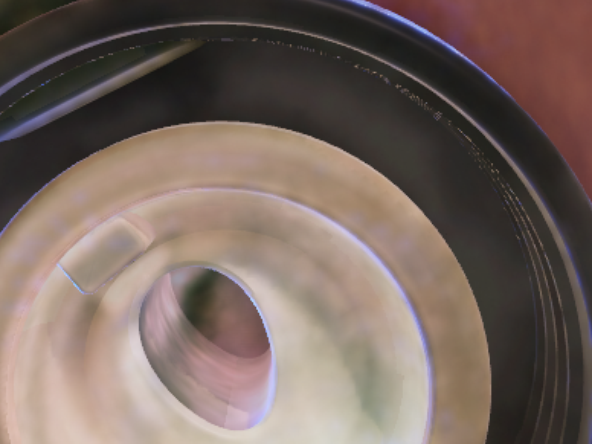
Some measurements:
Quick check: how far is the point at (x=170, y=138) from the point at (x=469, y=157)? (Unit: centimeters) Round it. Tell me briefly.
About 3 centimetres apart.
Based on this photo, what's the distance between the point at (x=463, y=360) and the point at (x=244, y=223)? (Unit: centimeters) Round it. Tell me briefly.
Looks like 2 centimetres.
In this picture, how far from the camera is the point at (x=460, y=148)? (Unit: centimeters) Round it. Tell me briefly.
About 9 centimetres.
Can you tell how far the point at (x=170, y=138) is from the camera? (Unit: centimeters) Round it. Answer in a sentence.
The camera is 8 centimetres from the point at (x=170, y=138).
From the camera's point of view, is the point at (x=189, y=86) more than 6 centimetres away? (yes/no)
yes
